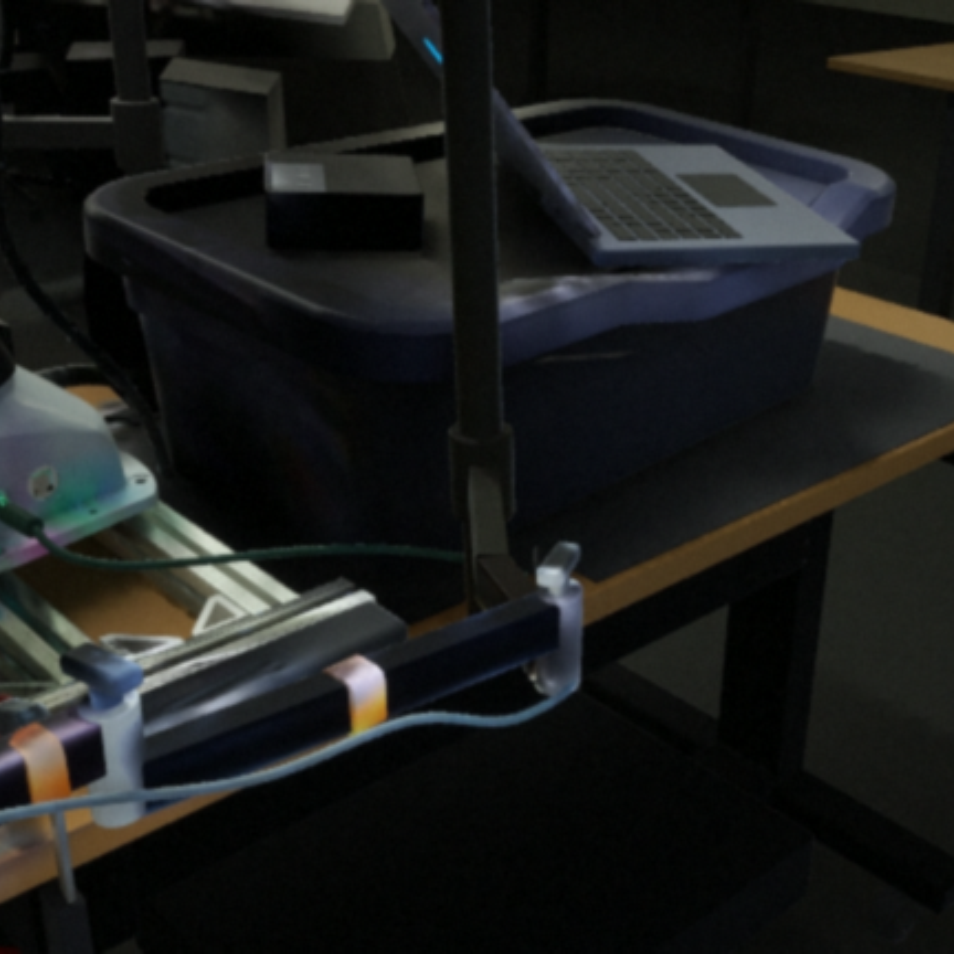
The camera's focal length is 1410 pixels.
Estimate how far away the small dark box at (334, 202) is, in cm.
103.5
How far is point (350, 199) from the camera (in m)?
1.04
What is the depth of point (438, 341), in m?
0.89
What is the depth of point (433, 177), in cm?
126.2
